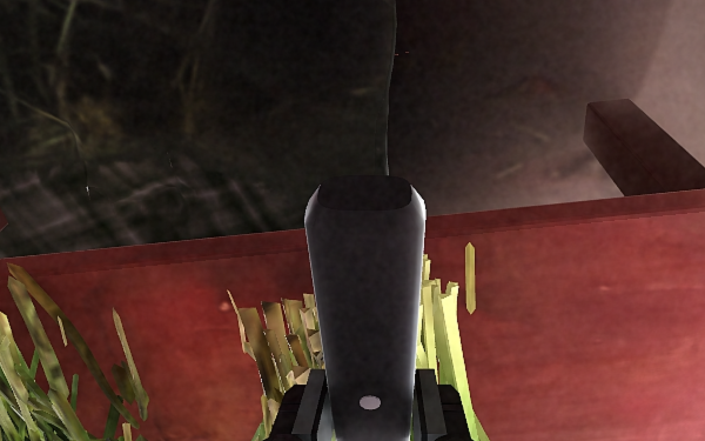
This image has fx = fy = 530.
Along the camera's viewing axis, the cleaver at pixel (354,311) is 0.128 m out.
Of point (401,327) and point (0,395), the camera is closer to point (401,327).
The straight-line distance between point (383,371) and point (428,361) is 0.126 m.
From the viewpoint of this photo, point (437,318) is 0.259 m away.
